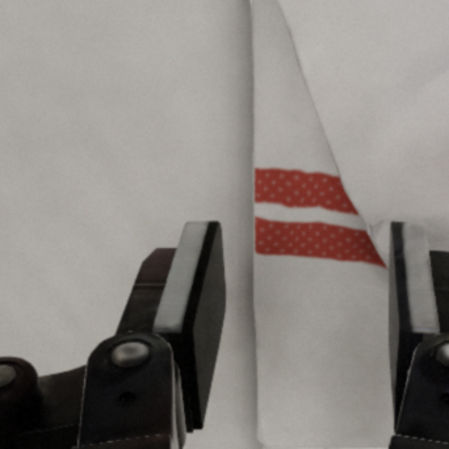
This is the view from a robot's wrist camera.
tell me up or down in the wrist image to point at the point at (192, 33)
Up.
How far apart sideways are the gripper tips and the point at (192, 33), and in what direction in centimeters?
Left 2.7 cm.
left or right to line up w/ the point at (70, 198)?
Left.
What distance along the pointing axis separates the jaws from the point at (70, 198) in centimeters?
5.0 cm.
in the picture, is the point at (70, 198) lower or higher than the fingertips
Higher.
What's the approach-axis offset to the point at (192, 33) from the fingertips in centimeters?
5.1 cm.
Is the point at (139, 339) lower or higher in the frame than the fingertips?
Lower.
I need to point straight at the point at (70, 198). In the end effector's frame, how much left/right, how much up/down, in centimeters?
Left 6.2 cm and down 1.2 cm.
